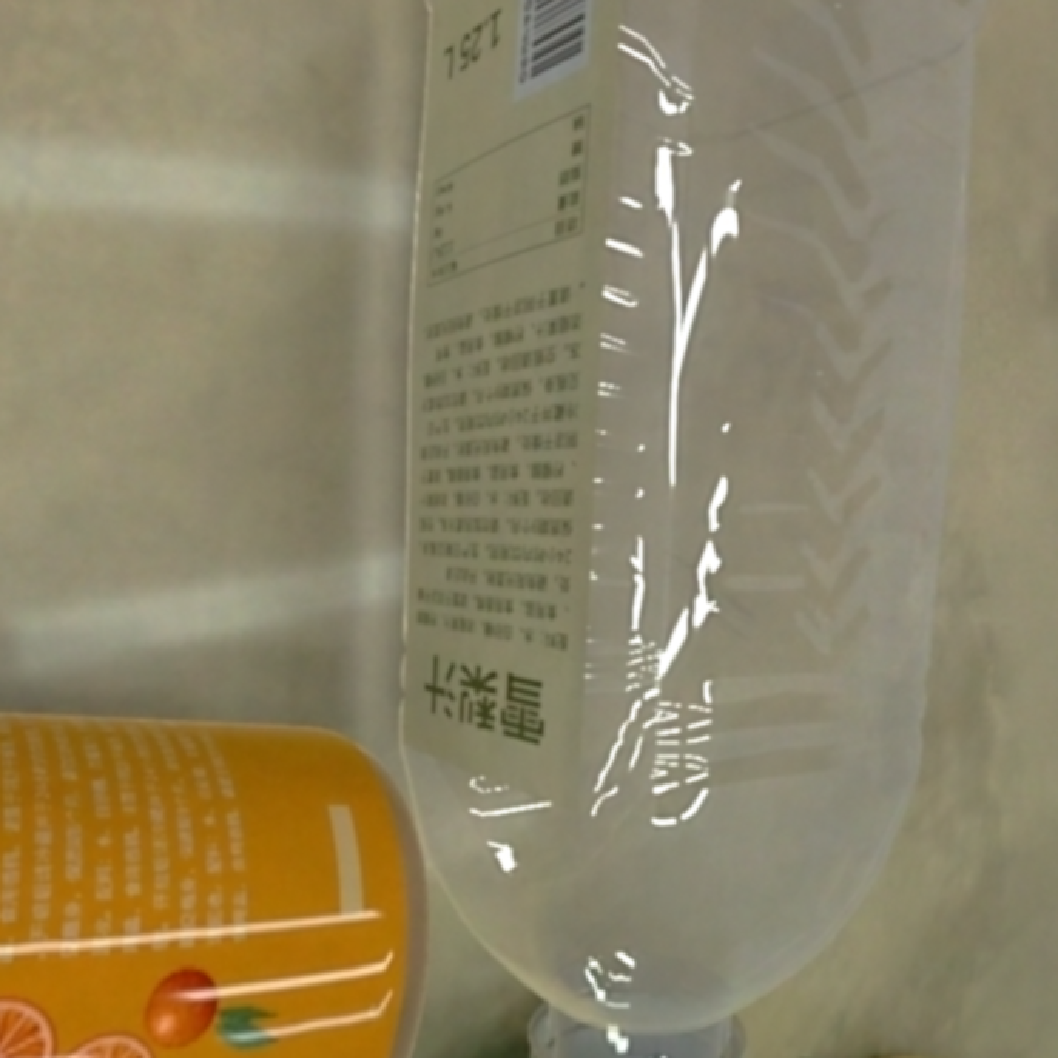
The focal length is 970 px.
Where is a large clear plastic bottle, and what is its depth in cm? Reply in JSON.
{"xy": [702, 352], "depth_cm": 13.1}
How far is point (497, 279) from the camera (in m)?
0.152
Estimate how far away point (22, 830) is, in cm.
9.9
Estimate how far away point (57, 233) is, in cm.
14.6
